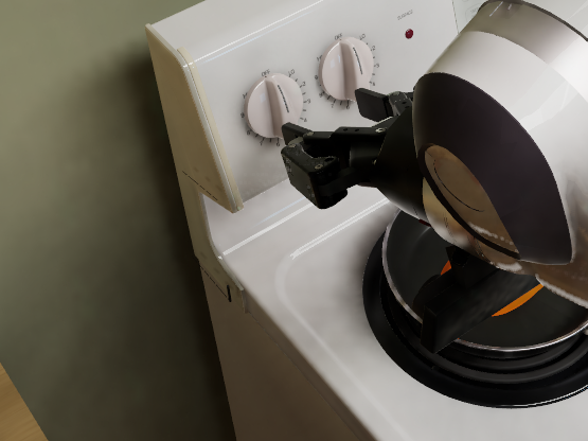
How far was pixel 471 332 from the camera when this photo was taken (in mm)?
848

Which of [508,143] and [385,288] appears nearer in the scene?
[508,143]

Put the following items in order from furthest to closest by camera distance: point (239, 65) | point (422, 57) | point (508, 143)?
1. point (422, 57)
2. point (239, 65)
3. point (508, 143)

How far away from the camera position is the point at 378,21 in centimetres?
82.7

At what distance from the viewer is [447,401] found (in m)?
0.820

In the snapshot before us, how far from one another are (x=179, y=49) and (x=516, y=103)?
40.0 centimetres

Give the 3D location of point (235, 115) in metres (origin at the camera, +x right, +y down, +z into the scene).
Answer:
(-0.046, -0.083, 0.786)

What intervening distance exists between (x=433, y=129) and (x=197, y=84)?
0.358 m

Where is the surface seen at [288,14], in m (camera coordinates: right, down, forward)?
(-0.004, -0.162, 0.783)

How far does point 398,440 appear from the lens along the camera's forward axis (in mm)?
793

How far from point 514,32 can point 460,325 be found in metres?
0.243

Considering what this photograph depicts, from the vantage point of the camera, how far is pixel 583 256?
17.64 inches

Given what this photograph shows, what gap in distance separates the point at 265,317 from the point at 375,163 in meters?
0.320

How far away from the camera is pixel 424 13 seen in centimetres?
84.9

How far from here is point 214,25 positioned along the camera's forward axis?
30.38 inches

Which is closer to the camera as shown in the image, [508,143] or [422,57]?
[508,143]

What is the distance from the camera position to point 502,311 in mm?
857
